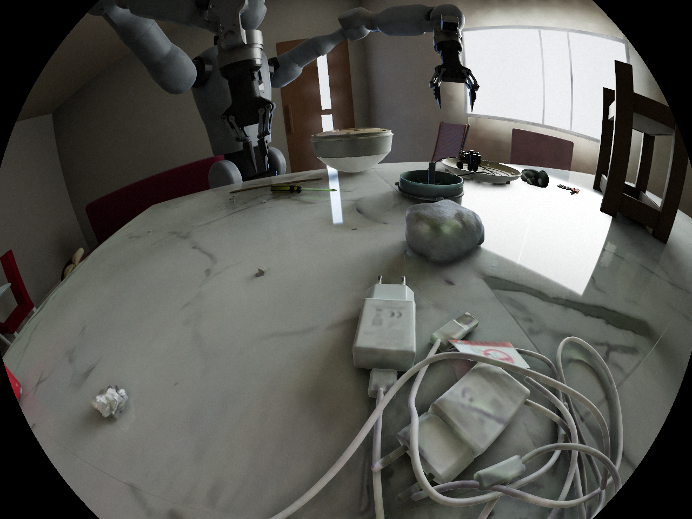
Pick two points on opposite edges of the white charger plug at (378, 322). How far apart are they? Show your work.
Physical size ≈ 3.3 cm
Opposite edges: (357, 322), (416, 323)
Apparent size = √((416 − 357)² + (323 − 322)²) = 59 px
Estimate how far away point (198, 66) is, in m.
0.451
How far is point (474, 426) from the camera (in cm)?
7.7
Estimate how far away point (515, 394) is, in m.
0.084
